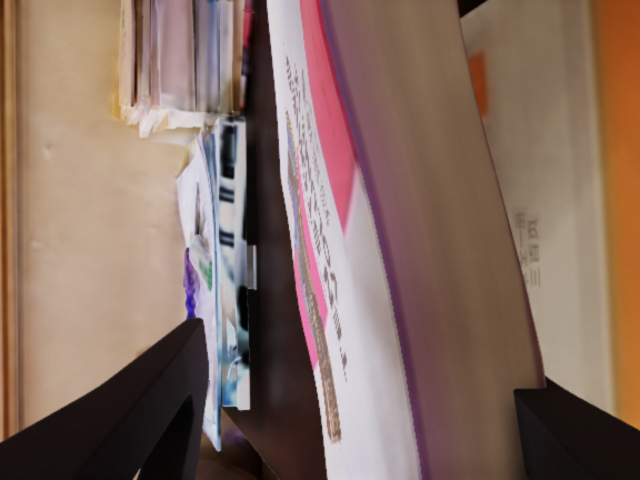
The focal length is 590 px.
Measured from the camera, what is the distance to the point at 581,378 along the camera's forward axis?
6.87 inches

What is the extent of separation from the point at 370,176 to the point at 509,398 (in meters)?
0.037

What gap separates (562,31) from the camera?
0.176 meters

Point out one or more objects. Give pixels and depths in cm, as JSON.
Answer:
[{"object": "exercise book", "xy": [130, 43], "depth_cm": 59.9}]

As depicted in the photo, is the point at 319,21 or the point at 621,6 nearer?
the point at 319,21

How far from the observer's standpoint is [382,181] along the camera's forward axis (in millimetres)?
90

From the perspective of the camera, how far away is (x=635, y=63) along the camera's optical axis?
0.154m

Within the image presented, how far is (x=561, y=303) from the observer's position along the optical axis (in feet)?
0.594

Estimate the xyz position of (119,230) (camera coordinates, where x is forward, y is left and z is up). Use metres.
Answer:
(0.771, 0.261, 0.012)

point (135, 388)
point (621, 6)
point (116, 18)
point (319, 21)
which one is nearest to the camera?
point (135, 388)

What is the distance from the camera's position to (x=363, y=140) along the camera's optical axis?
0.093 metres

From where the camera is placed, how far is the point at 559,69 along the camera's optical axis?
0.178 metres

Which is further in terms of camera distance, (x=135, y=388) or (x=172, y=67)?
(x=172, y=67)

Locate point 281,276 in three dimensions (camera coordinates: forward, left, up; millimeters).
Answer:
(523, 34, -32)

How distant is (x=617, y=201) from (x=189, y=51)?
1.730 ft

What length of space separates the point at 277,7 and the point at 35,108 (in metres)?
0.652

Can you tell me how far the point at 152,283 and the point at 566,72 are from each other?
68.6 centimetres

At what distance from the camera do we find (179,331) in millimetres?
103
